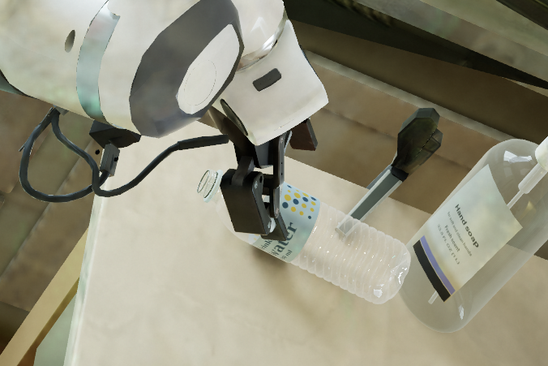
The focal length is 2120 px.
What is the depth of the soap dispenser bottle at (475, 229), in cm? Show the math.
True span ≈ 8.9 cm
Edges: (444, 201), (518, 269)
Span in pixels = √((518 - 444)² + (269 - 201)²) = 100 px
Distance from the camera = focal length · true span / span in pixels = 2120 · 8.9 / 100 = 188.7 cm
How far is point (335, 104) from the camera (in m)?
2.382
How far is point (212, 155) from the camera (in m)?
1.899
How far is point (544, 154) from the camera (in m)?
1.755
